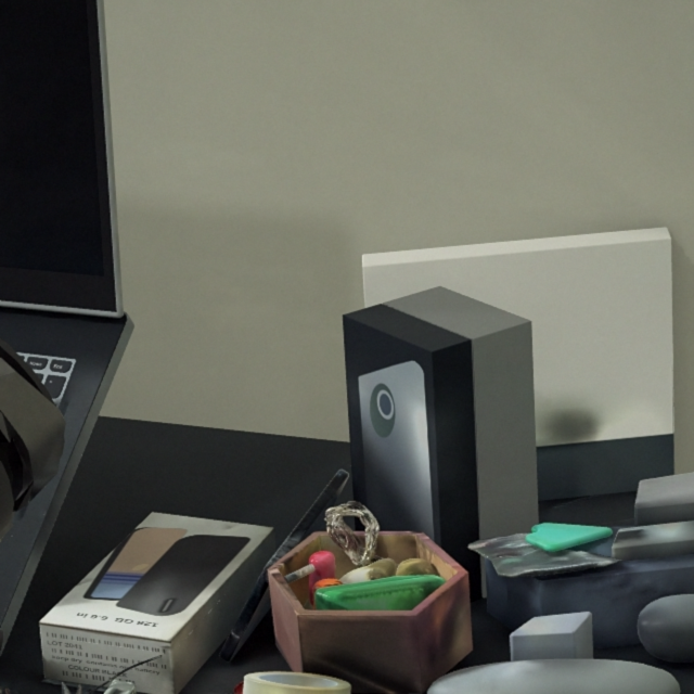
<question>Find the depth of pixel (378, 550).</question>
<answer>Approx. 1.57 metres.</answer>
<question>how far away is the mint green wedge located at (551, 542) from the camera in this shot</question>
<answer>Approx. 1.55 metres.</answer>
<question>Find the distance between the upright box located at (514, 418) and the camera.</question>
<answer>Approx. 1.60 metres.</answer>
<question>Need depth of pixel (642, 522) from the camera.</question>
<answer>Approx. 1.58 metres.</answer>
